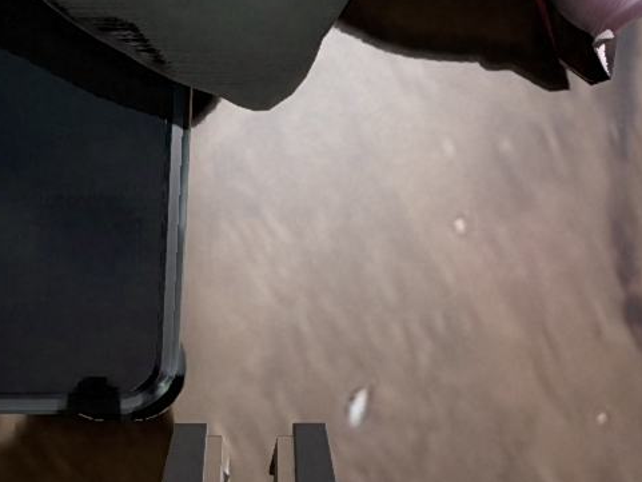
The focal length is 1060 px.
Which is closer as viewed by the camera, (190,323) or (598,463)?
(190,323)

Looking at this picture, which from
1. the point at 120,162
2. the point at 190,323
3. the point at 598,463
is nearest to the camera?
the point at 120,162

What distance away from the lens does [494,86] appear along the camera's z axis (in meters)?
0.207

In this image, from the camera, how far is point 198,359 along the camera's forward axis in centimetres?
20.1

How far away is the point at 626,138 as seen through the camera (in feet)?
0.704

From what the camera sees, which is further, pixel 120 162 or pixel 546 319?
pixel 546 319

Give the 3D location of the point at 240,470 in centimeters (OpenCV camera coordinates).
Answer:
(-1.6, 4.4, 20.6)

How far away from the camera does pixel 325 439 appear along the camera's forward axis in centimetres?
13.0

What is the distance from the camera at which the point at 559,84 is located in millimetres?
210

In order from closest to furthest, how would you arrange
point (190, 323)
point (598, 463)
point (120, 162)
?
point (120, 162) < point (190, 323) < point (598, 463)

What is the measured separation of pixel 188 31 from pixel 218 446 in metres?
0.050

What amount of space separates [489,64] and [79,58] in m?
0.080

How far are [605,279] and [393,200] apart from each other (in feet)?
0.157

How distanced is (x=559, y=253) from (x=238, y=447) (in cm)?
7.5

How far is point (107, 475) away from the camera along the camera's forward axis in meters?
0.200

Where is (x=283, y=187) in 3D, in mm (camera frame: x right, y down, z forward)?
(-7, -10, 200)

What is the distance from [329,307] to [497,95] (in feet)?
0.173

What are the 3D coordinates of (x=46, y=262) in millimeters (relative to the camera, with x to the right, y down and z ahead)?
(-47, 4, 177)

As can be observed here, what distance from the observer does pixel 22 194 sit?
0.175m

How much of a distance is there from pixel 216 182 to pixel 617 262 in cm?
8.3

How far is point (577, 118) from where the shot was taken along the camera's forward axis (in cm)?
21.2

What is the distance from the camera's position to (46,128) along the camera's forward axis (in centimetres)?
17.4

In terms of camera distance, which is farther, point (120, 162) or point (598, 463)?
point (598, 463)
